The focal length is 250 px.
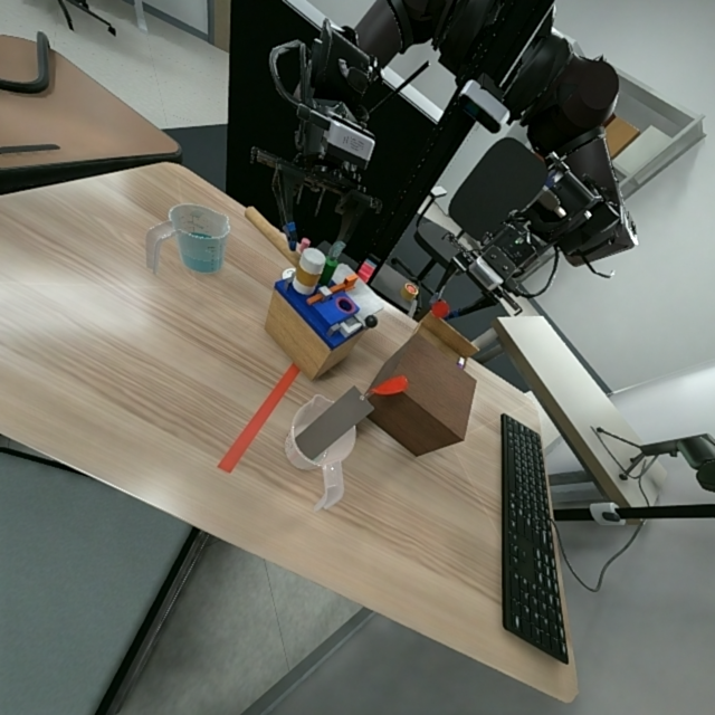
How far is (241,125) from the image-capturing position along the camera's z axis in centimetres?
106.4

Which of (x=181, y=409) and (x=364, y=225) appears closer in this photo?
(x=181, y=409)

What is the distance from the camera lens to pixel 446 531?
17.05 inches

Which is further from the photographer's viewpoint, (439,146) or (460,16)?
(439,146)

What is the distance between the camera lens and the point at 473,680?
1.678ft

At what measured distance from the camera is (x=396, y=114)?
2.862 feet

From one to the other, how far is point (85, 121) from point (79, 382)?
2.164 ft

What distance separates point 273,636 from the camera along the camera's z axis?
30.86 inches

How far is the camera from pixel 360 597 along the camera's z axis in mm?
334

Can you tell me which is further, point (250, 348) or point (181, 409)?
point (250, 348)

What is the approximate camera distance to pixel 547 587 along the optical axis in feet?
1.44

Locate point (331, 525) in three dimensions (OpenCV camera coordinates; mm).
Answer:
(-38, 246, 363)

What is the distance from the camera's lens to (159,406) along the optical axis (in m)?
0.35

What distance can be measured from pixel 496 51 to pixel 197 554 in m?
1.39

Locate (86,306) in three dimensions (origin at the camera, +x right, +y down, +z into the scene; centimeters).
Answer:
(-40.5, -7.6, 37.1)

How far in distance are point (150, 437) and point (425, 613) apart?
1.490ft

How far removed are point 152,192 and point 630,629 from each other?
4.299 feet
